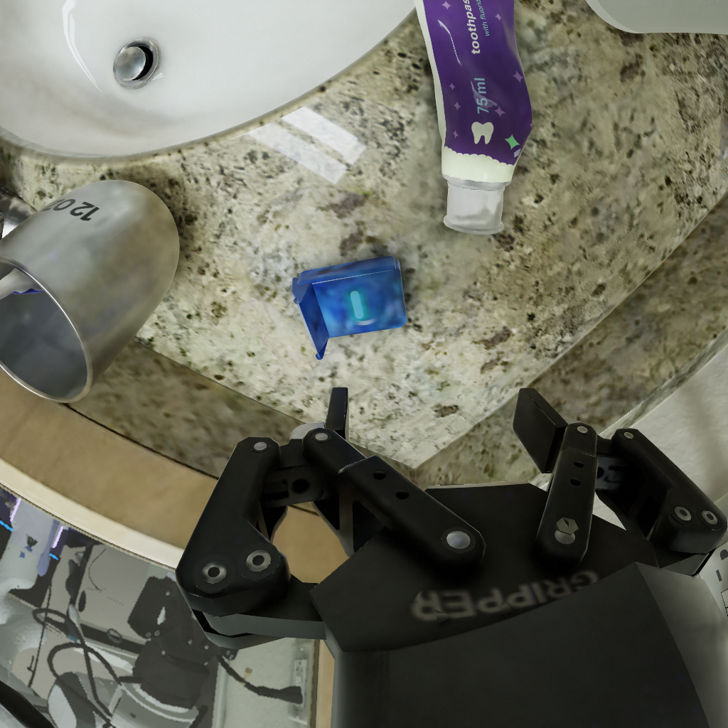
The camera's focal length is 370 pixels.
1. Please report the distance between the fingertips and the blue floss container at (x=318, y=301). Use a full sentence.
The blue floss container at (x=318, y=301) lies roughly 8.7 centimetres from the fingertips.
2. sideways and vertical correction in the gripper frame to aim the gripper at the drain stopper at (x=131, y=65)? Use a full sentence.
To center the drain stopper at (x=131, y=65) on the tool axis, the gripper moves 24.8 centimetres to the left and 25.7 centimetres up.
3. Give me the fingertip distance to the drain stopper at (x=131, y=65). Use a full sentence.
The drain stopper at (x=131, y=65) lies roughly 38.7 centimetres from the fingertips.
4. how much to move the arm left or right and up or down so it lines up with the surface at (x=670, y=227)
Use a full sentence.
The lateral and vertical move bringing the gripper in line with the surface at (x=670, y=227) is 17.8 centimetres to the right and 9.7 centimetres up.
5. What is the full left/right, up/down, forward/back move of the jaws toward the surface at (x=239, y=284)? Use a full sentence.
The end effector reaches the surface at (x=239, y=284) with its fingertips after moving 10.9 centimetres to the left, 4.2 centimetres up and 7.3 centimetres forward.
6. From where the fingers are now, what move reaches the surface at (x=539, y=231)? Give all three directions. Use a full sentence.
The TCP reaches the surface at (x=539, y=231) after a tool-frame translation of 7.3 centimetres to the right, 7.8 centimetres up and 5.7 centimetres forward.
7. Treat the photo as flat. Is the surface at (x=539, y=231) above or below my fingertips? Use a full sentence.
The surface at (x=539, y=231) appears above the fingertips in the photo.
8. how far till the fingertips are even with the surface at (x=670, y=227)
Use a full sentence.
Along the tool axis, the surface at (x=670, y=227) sits beyond the tool tip by 4.9 centimetres.
